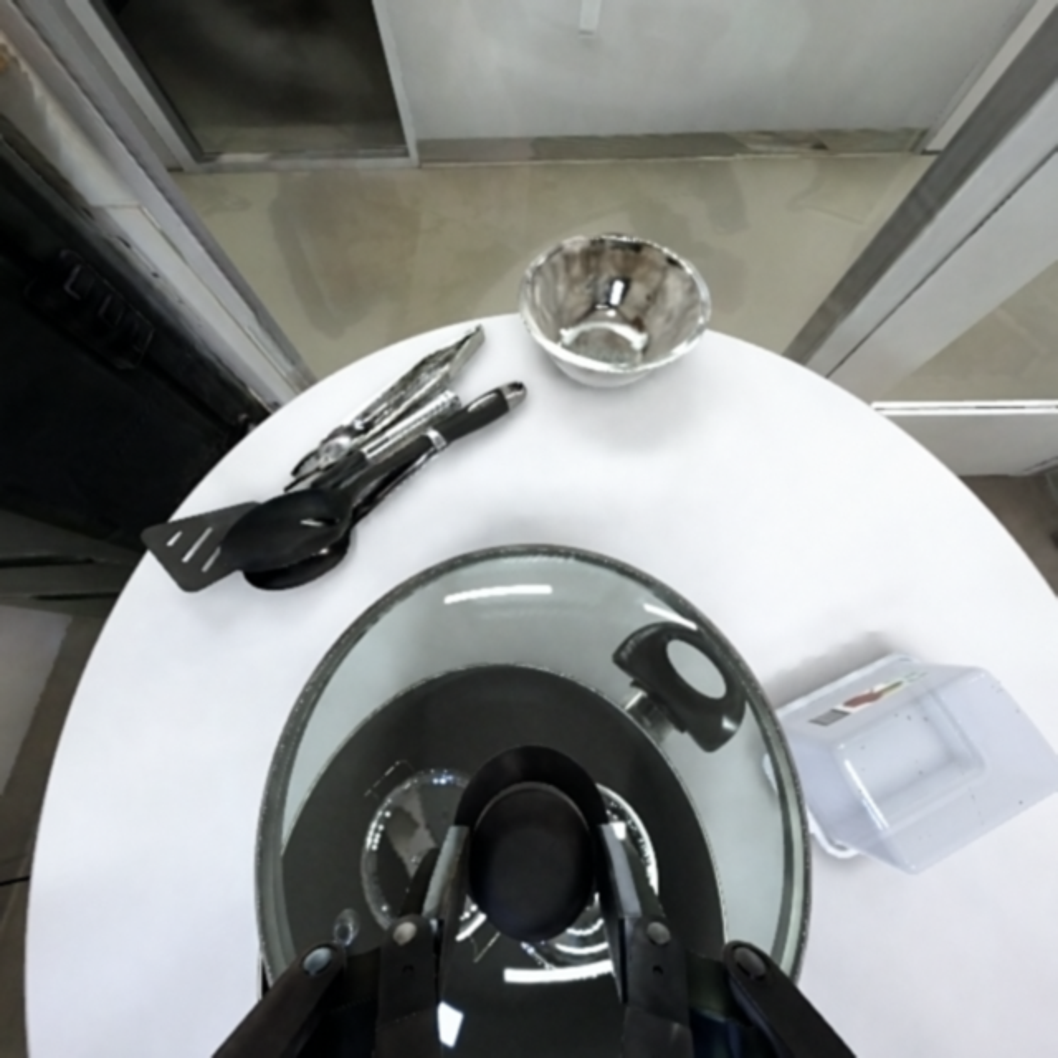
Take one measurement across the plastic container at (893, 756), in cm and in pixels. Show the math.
True span ≈ 15.4 cm
Opposite edges: (813, 817), (1013, 699)
Span in the image = √((1013 - 813)² + (817 - 699)²) = 232 px
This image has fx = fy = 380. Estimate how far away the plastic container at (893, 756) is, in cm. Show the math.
Distance from the camera = focal length × true span / span in the image = 380 × 15.4 / 232 = 25.2 cm
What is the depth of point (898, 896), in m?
0.28
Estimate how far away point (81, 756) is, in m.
0.32
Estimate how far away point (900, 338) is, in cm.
68.6
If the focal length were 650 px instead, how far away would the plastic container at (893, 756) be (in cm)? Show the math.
Distance from the camera = focal length × true span / span in the image = 650 × 15.4 / 232 = 43.1 cm
